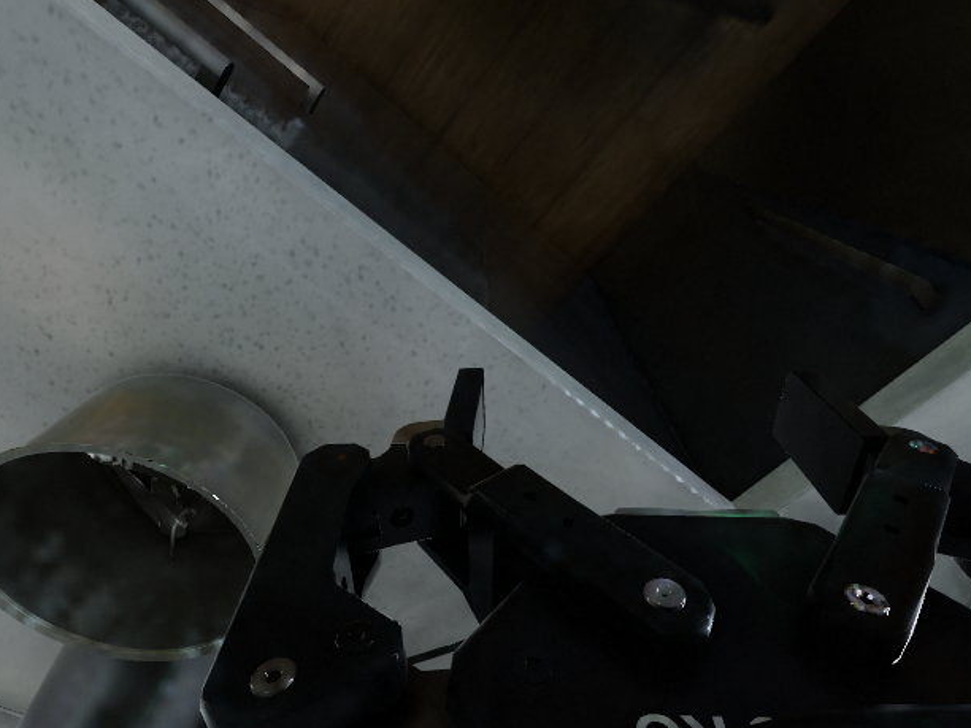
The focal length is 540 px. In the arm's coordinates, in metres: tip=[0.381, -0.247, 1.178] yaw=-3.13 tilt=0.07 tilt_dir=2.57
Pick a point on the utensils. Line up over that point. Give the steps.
Utensils: at (165, 509)
Going straight down, the gripper lands at: (504, 135)
Gap right in the image ≈ -0.283 m
Gap up in the image ≈ -0.193 m
Image right, in the arm's axes = (cos(yaw), sin(yaw)) = (cos(-3.13), sin(-3.13)) = (-1.000, -0.012)
Image up, in the arm's axes = (-sin(yaw), cos(yaw)) = (0.012, -1.000)
Move = gap right * image right + gap up * image up = -0.283 * (-1.000, -0.012) + (-0.193) * (0.012, -1.000) = (0.281, 0.196) m
Goal = tip + move = (0.381, -0.247) + (0.281, 0.196) = (0.662, -0.051) m
Distance to move = sqrt(0.281^2 + 0.196^2) = 0.343 m
Lined up before moving (within 0.02 m)? 0.343 >= 0.02, so no
